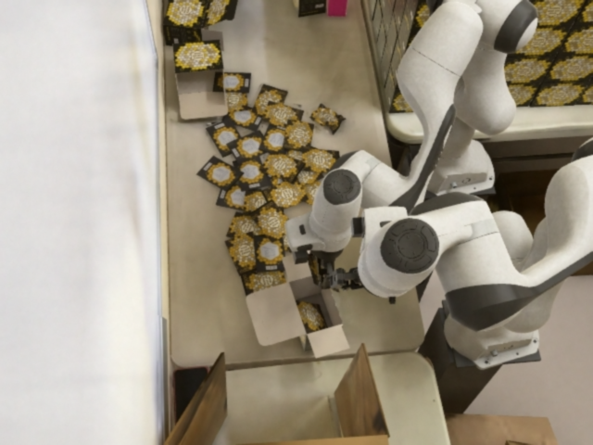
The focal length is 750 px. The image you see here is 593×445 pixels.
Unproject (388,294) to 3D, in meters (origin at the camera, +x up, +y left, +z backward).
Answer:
(-0.100, -0.128, -1.042)

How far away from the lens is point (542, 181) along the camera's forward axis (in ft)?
8.452

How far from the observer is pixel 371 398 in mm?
1343

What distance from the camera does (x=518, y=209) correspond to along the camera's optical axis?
262.8 centimetres

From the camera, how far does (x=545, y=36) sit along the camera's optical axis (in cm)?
187.9

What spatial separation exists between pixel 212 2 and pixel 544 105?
3.267 feet

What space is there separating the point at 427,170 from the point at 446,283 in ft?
1.465

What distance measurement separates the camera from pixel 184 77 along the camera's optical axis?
215.4 centimetres

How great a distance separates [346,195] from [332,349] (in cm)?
43.6

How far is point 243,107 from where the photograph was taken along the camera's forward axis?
2101 millimetres

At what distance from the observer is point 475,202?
0.974 metres

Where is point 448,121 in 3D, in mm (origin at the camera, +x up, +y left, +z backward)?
(183, -277, -1366)

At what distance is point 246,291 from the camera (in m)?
1.828

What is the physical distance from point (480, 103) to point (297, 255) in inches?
21.42

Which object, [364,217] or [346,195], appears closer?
[364,217]

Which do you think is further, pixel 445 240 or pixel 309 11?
pixel 309 11
